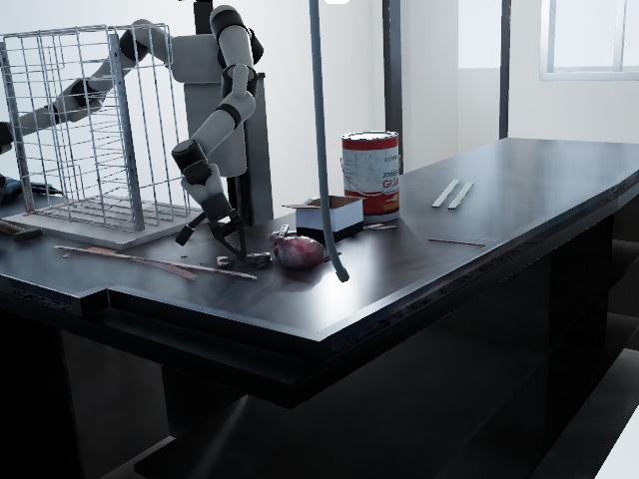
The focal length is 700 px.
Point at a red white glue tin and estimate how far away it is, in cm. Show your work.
Location: (380, 156)
Edges: (343, 179), (399, 177)
Apparent span = √((399 - 343)² + (179 - 177)²) = 56 px
True span ≈ 14.1 cm
Distance = focal length × true span / apparent span = 700 × 14.1 / 56 = 176.2 cm
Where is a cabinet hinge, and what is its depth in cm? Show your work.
Location: (249, 258)
Edges: (217, 263), (271, 258)
Apparent span = √((271 - 217)² + (263 - 258)²) = 54 px
True span ≈ 11.5 cm
Distance = focal length × true span / apparent span = 700 × 11.5 / 54 = 149.1 cm
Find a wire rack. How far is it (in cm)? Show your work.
Location: (163, 219)
Edges: (98, 25), (102, 245)
Apparent span = √((102 - 98)² + (245 - 25)²) = 220 px
True span ≈ 53.2 cm
Distance = focal length × true span / apparent span = 700 × 53.2 / 220 = 169.3 cm
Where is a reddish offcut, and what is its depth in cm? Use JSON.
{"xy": [178, 272], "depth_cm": 146.9}
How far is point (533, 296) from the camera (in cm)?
188.1
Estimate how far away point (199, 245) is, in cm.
166.3
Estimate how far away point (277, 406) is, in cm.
169.6
